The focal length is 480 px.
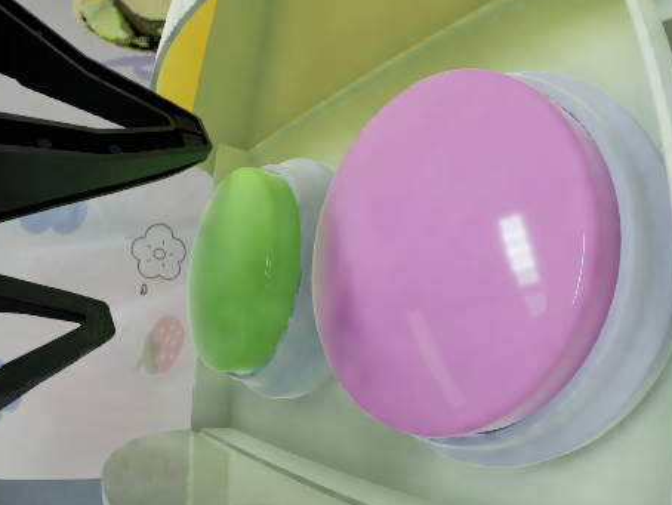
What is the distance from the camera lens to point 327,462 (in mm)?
142

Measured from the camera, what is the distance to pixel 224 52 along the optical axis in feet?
0.736

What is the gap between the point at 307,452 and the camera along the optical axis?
0.152 metres

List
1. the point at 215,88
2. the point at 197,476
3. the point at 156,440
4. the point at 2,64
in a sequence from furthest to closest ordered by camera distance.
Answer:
the point at 215,88 > the point at 156,440 > the point at 197,476 > the point at 2,64

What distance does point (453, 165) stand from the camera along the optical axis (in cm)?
7.5

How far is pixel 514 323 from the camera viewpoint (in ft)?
0.212

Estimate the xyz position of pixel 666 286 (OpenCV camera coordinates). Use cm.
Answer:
(5.2, 0.5, 6.4)

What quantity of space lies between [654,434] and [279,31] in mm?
239

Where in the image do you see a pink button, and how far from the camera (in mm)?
[524,234], 65 mm

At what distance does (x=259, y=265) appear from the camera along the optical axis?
0.134 meters

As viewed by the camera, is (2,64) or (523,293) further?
(2,64)

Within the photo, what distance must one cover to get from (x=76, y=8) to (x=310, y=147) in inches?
4.60

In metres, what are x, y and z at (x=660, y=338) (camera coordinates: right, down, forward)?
(0.052, 0.014, 0.064)

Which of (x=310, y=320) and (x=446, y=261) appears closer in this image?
(x=446, y=261)

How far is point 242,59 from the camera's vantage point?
0.776 feet

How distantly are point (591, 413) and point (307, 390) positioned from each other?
0.320 feet

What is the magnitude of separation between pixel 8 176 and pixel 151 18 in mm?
154

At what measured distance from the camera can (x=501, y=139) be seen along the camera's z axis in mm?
71
